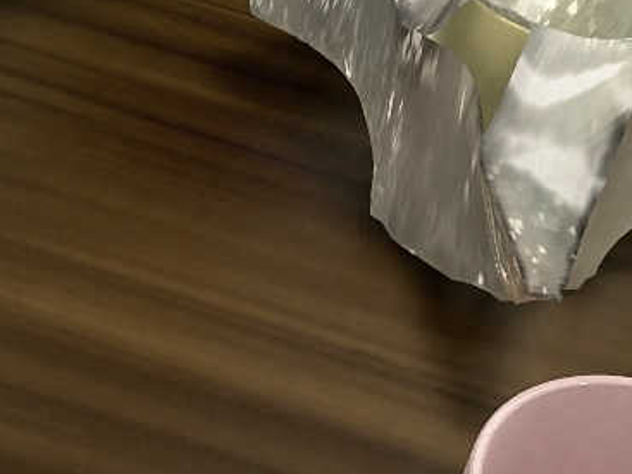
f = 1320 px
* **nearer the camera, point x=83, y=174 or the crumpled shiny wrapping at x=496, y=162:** The crumpled shiny wrapping at x=496, y=162
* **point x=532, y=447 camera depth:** 12 inches
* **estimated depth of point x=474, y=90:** 16 inches
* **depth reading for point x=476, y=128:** 16 inches
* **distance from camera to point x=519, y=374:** 17 inches
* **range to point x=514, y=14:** 16 inches
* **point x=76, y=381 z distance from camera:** 15 inches
